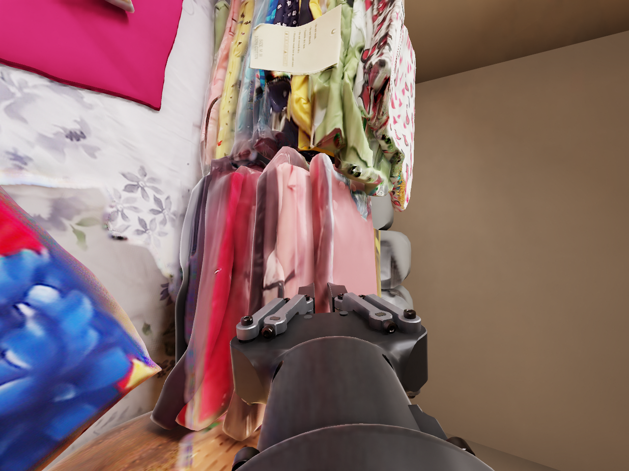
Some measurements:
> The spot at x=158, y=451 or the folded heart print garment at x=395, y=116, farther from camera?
folded heart print garment at x=395, y=116
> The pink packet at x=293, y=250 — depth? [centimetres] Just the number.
21.5
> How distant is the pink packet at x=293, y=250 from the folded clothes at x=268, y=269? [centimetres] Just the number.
2.7
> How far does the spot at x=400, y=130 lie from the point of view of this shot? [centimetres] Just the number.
40.3
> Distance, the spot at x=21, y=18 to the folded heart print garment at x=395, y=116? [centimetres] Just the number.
42.1
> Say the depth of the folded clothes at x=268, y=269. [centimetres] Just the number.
21.1
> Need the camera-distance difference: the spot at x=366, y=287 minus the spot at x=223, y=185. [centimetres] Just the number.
10.4
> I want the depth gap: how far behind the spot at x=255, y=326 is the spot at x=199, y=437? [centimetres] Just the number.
11.2
